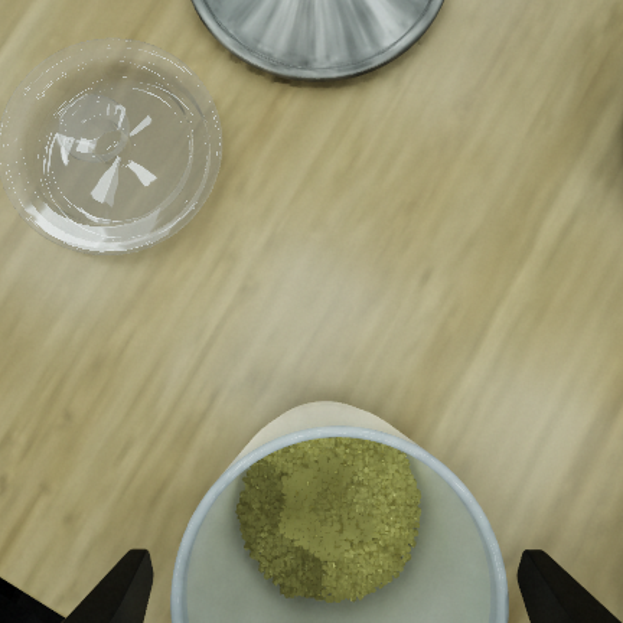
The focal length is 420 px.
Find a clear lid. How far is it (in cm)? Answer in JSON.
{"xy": [80, 140], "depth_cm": 15.7}
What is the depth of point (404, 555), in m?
0.142
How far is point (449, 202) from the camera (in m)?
0.185
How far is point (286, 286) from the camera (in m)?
0.182
